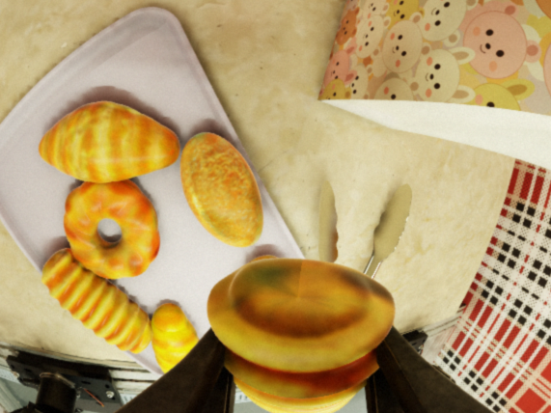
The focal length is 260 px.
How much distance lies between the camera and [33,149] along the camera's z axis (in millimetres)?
178

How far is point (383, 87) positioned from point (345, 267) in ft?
0.475

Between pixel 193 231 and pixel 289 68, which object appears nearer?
pixel 289 68

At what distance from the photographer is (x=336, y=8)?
219 mm

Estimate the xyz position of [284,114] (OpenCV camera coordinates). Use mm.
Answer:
(7, -91, 248)

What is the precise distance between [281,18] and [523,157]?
0.816 ft

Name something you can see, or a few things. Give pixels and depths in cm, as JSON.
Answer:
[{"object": "golden pointed striped bread", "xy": [105, 143], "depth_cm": 17.0}, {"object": "orange ring shaped bread", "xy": [83, 208], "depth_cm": 19.6}, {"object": "oval bread", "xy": [233, 203], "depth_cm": 21.0}]

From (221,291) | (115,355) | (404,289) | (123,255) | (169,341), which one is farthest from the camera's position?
(404,289)

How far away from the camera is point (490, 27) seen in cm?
7.4

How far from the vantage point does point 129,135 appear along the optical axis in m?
0.181

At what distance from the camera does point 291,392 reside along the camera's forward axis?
65mm

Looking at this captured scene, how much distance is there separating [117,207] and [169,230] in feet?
0.195

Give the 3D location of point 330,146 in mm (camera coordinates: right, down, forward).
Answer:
(59, -65, 273)

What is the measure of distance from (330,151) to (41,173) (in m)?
0.309

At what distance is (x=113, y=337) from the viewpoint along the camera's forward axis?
0.740 feet

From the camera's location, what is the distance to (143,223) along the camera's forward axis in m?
0.219

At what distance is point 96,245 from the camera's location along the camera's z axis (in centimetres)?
21.5

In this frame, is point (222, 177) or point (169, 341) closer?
point (222, 177)
